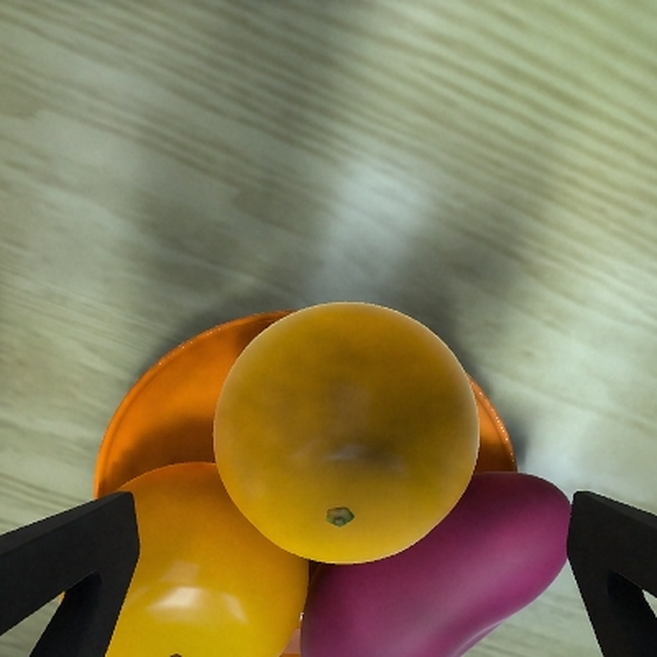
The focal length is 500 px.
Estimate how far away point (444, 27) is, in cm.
15.3
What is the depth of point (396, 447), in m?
0.11
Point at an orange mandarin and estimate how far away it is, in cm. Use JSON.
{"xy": [301, 432], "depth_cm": 11.4}
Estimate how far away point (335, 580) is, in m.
0.16
